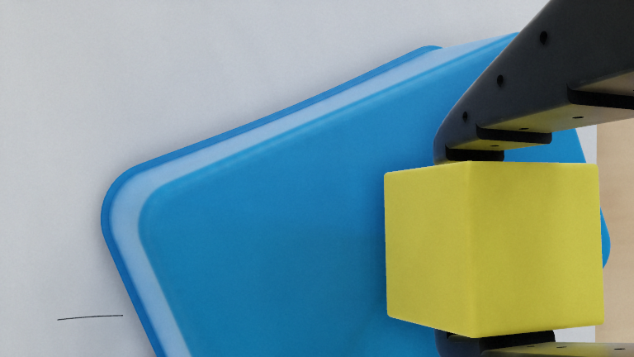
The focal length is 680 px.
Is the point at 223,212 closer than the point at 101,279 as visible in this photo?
Yes

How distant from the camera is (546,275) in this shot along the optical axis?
0.100 m

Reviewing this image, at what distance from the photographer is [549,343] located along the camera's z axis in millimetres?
101

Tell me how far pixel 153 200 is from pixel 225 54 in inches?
2.05

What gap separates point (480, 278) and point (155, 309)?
6.4 cm

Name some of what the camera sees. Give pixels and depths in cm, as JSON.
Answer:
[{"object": "yellow cube", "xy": [524, 253], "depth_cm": 9.9}]

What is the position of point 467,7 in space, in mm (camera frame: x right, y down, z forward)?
(40, -45, 180)

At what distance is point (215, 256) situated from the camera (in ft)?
0.380

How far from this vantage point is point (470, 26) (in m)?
0.181

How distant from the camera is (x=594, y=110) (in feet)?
0.279

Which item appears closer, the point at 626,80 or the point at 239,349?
the point at 626,80

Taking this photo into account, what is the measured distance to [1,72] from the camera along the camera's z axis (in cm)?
13.5

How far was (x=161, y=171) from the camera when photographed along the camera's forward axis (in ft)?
0.431

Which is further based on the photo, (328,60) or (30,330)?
(328,60)

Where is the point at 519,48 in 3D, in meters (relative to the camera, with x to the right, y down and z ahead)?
(0.026, -0.017, 0.089)

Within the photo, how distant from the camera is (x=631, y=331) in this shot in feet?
0.703

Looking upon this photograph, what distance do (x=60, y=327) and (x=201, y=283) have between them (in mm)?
43
